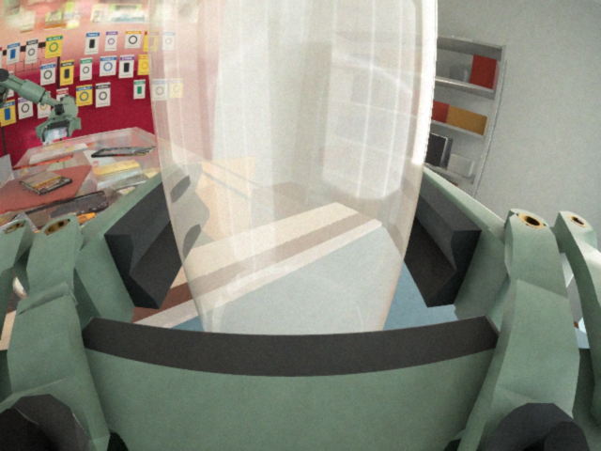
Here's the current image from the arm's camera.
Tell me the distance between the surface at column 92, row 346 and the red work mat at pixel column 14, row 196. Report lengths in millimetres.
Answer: ~548 millimetres
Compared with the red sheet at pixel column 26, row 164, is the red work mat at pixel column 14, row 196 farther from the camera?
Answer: no
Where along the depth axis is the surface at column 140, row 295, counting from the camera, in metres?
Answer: ~0.055 metres
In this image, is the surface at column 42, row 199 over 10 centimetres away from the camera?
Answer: yes
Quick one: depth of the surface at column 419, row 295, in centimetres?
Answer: ~20.3 centimetres
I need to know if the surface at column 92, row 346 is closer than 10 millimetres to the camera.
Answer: no
